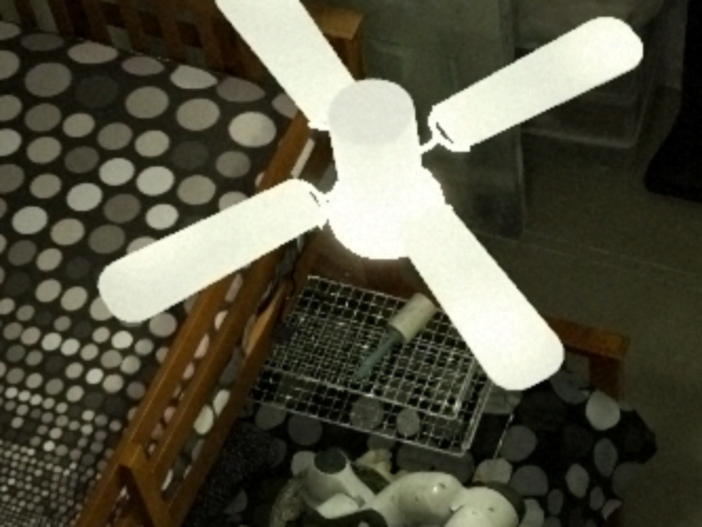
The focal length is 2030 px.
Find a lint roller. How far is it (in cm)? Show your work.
Location: (418, 304)
Edges: (358, 377), (428, 299)
Size in pixels = √((428 - 358)² + (377 - 299)²) = 105 px
True size ≈ 23.4 cm
Distance from the camera = focal length · true size / size in pixels = 2030 · 23.4 / 105 = 452.4 cm
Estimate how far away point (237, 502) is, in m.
4.687
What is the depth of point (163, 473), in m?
3.790
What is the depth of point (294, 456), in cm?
473.2
